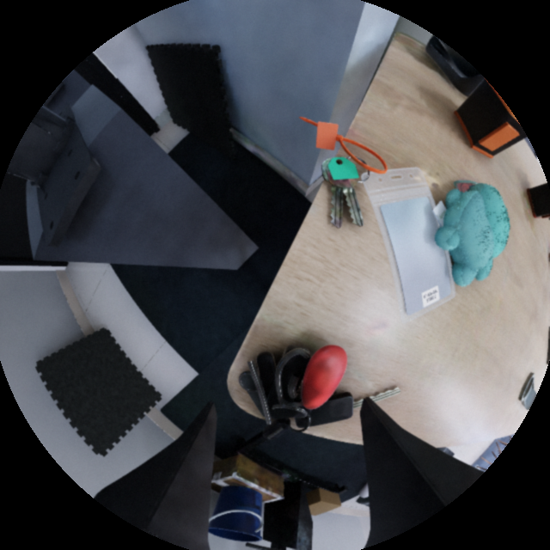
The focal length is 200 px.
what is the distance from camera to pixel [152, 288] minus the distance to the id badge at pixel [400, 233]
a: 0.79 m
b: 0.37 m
a
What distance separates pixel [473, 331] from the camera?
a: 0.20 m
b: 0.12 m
b
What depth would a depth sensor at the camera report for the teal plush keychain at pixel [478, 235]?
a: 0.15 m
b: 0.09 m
b
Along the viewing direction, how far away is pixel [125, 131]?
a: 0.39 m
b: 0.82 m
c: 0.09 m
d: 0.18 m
c
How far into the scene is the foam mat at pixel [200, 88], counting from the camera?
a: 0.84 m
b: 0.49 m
b
